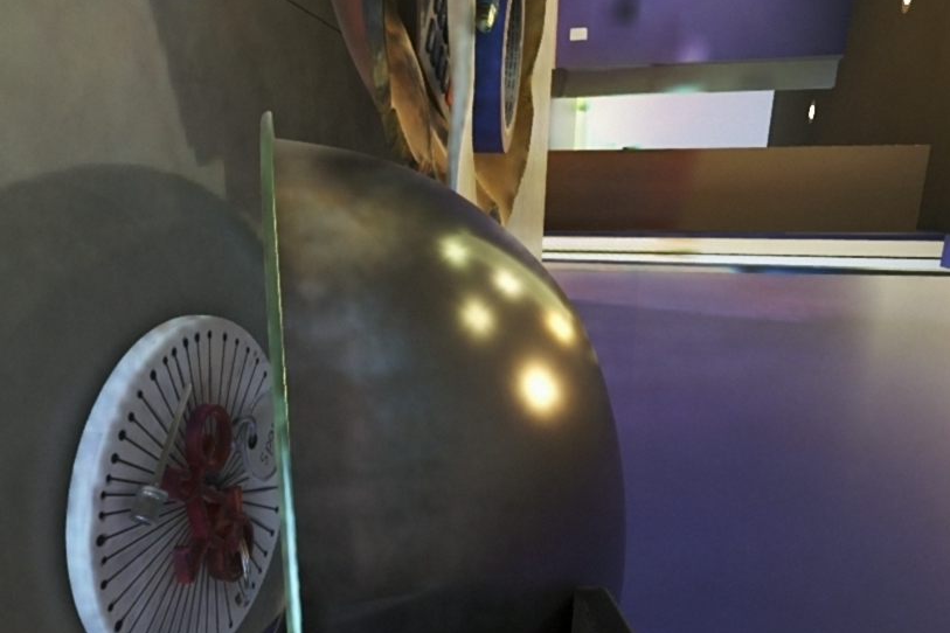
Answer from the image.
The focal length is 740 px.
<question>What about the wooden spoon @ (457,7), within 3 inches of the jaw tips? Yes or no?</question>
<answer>No</answer>
